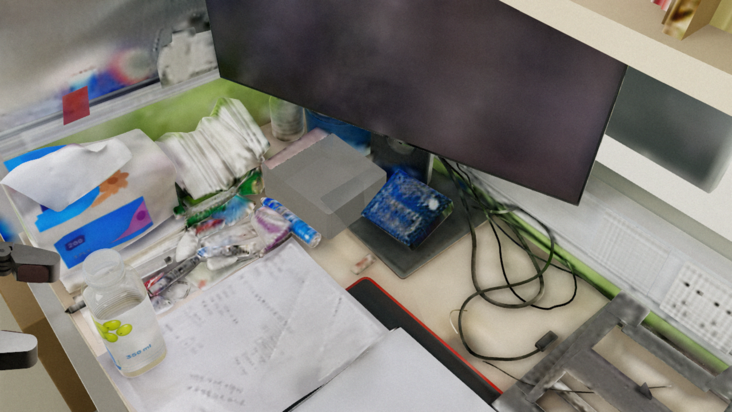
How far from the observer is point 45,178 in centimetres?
78.4

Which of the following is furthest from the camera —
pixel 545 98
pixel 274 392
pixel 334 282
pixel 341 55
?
pixel 334 282

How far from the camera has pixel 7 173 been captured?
82.3cm

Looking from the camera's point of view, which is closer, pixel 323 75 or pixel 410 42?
pixel 410 42

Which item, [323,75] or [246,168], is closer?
[323,75]

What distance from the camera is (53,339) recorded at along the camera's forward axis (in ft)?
4.325

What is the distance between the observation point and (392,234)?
3.038ft

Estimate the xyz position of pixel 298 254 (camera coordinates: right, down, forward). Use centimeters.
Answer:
(-9.7, 6.9, 92.2)

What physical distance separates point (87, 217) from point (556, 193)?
603 millimetres

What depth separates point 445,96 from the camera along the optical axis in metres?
0.788

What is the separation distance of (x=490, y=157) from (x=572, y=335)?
255mm

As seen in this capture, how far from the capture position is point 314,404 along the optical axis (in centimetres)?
76.0

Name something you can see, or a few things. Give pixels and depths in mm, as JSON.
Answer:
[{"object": "grey box", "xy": [317, 163], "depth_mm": 978}, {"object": "clear water bottle", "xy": [110, 308], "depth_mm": 687}, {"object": "book", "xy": [686, 24], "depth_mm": 410}, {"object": "white tissues", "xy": [210, 148], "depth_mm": 972}, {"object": "blue-and-white pen", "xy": [202, 252], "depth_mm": 906}, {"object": "grey metal laptop stand", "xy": [588, 335], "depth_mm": 781}]

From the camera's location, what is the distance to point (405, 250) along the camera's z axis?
0.932 meters

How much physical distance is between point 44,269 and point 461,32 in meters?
0.544

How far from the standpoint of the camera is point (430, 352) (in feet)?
2.675

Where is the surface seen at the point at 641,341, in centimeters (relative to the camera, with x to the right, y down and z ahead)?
(32.6, 16.0, 76.0)

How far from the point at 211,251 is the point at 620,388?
55.6 centimetres
